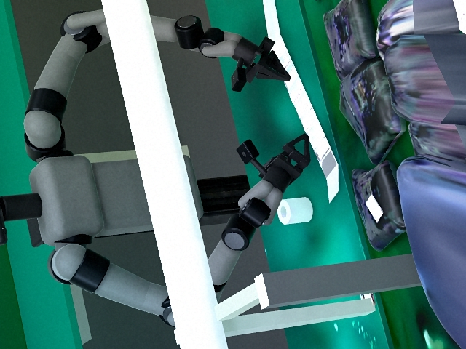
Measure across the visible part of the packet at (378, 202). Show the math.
Real size: about 16.9 cm
Edges: (373, 168), (386, 245)
Size in the image = sqrt((386 - 373)^2 + (245 - 168)^2) = 78 px
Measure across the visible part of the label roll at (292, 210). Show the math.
Real size: about 8.2 cm
Edges: (277, 212), (312, 209)
Size in the image = sqrt((312 - 277)^2 + (212 - 209)^2) = 35 px
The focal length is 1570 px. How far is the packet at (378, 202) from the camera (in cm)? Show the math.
Distance from the camera = focal length * real size / size in the image = 1570 * 16.9 / 78 = 340.2 cm
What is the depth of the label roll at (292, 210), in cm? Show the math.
Distance from the camera = focal length * real size / size in the image = 1570 * 8.2 / 35 = 367.8 cm
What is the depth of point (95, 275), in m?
3.560
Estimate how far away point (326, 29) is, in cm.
349.7
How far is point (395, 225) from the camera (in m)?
3.315
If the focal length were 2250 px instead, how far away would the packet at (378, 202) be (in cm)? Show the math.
Distance from the camera = focal length * real size / size in the image = 2250 * 16.9 / 78 = 487.5 cm
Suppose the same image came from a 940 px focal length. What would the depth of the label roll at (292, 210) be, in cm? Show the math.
Distance from the camera = focal length * real size / size in the image = 940 * 8.2 / 35 = 220.2 cm
